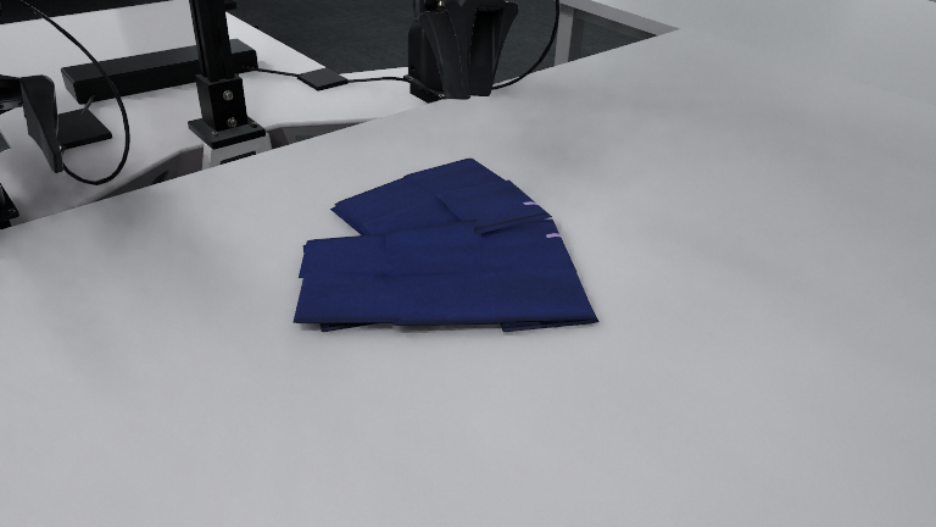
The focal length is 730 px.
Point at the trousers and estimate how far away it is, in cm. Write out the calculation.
Pixel: (519, 278)
Edges: (306, 245), (564, 245)
Size in pixels = 564 - 306 = 258 px
Real size ≈ 23.9 cm
Depth = focal length × real size / size in pixels = 730 × 23.9 / 258 = 67.6 cm
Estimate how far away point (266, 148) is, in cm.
92.8
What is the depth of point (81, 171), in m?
0.82
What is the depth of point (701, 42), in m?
1.22
